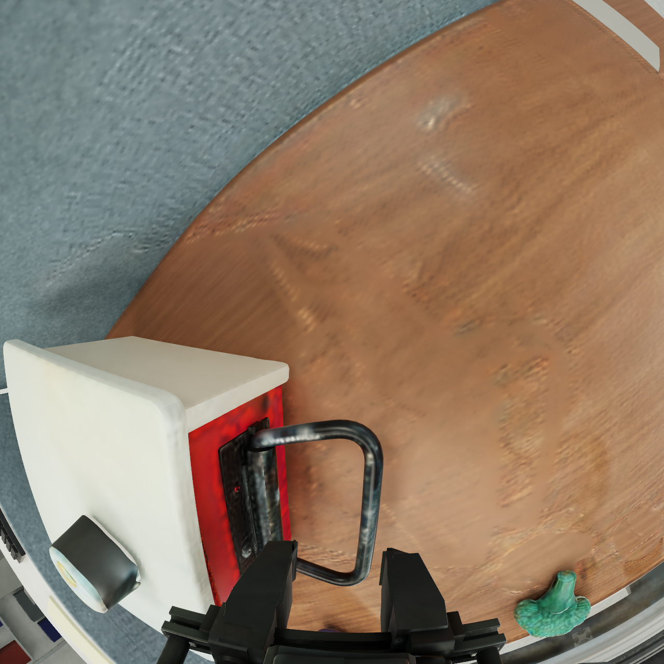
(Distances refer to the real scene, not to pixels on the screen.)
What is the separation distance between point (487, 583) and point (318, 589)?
12.0 centimetres

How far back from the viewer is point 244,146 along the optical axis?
164mm

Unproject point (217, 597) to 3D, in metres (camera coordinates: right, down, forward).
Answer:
(-0.052, 0.121, 0.113)

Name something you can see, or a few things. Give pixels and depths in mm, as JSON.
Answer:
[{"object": "green toy broccoli", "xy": [548, 614], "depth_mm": 129}]

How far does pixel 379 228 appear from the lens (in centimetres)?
16.0

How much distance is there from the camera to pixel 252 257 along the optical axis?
0.182 metres

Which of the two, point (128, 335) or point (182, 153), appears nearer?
point (182, 153)

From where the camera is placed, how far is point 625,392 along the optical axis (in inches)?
5.01

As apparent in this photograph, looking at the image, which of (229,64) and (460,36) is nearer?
(229,64)

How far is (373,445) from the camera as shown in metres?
0.128

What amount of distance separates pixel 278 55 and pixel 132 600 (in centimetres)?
27.8

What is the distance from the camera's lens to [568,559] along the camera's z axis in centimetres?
14.0

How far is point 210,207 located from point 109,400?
0.457 ft

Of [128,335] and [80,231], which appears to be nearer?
[80,231]

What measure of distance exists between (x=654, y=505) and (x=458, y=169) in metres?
0.238

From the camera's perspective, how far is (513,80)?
12.7 centimetres

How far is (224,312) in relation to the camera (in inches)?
7.52

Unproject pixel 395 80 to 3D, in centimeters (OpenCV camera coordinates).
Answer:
(3.5, -13.9, 14.7)
